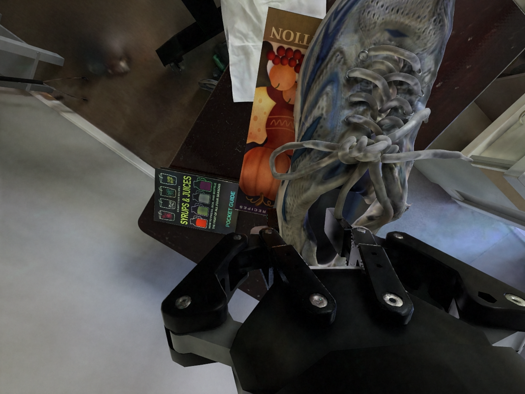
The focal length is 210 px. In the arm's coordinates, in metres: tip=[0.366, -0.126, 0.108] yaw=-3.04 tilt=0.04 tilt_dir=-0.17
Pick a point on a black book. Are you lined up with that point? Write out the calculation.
Black book: at (187, 208)
Where the gripper would land: (297, 210)
Offset right in the image: about -0.237 m
Offset up in the image: about -0.126 m
Image right, in the arm's axes = (cos(yaw), sin(yaw)) = (cos(-3.04), sin(-3.04)) = (-0.995, -0.101)
Image up, in the arm's axes = (-sin(yaw), cos(yaw)) = (0.101, -0.995)
Move = offset right * image right + offset up * image up = -0.237 * (-0.995, -0.101) + (-0.126) * (0.101, -0.995) = (0.223, 0.149) m
New position = tip + move = (0.366, -0.126) + (0.223, 0.149) = (0.589, 0.023) m
Length of the move = sqrt(0.223^2 + 0.149^2) = 0.268 m
Lined up (within 0.02 m)? 0.268 >= 0.02, so no
